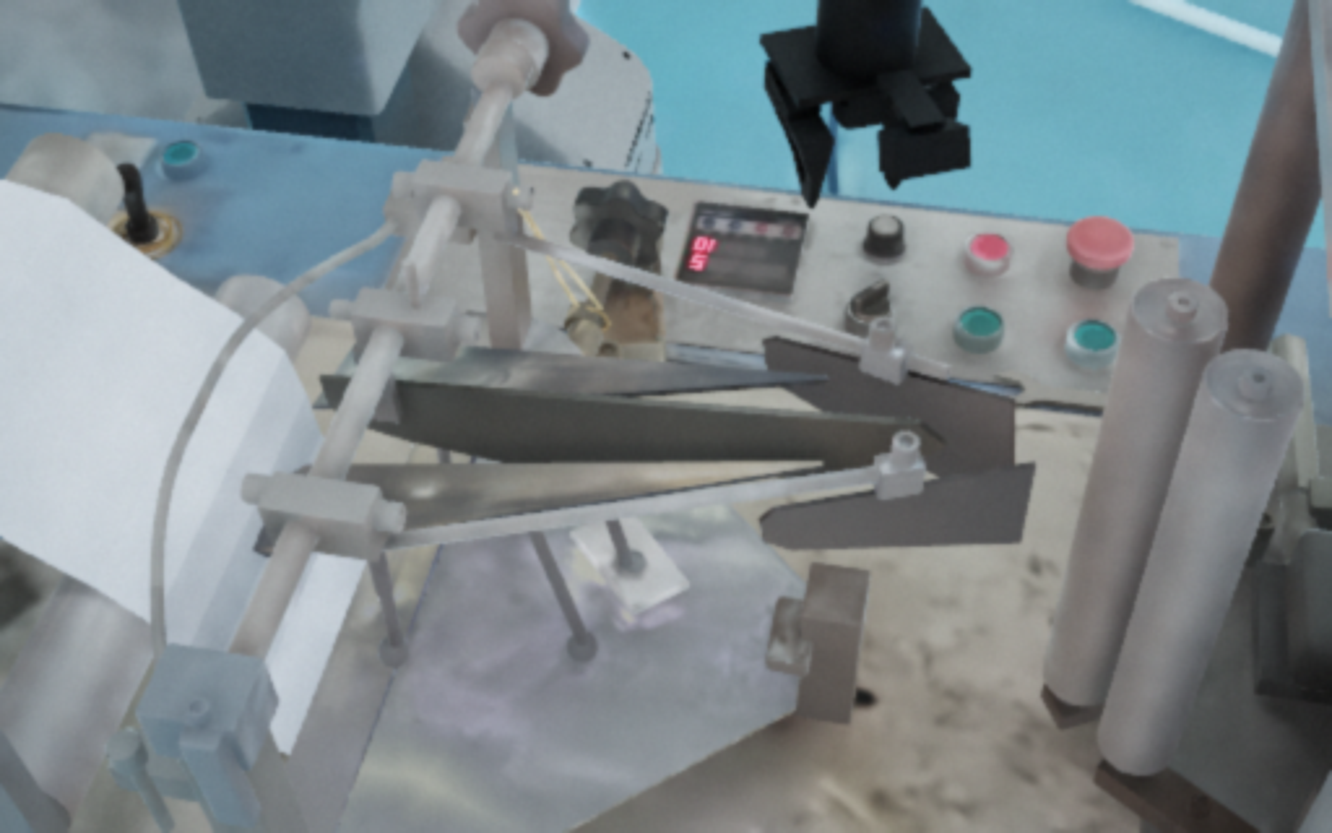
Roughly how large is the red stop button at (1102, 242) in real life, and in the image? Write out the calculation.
Real size ≈ 3.9 cm
Opposite edges: (1066, 242), (1133, 242)
Apparent size = 1133 - 1066 = 67 px
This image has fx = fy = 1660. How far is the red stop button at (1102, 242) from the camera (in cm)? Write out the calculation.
Distance = focal length · real size / apparent size = 1660 · 3.9 / 67 = 96.6 cm
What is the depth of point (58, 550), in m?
0.725
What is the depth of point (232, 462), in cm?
80.4
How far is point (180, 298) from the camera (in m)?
0.820
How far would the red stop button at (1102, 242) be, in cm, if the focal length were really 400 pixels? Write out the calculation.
Distance = focal length · real size / apparent size = 400 · 3.9 / 67 = 23.3 cm
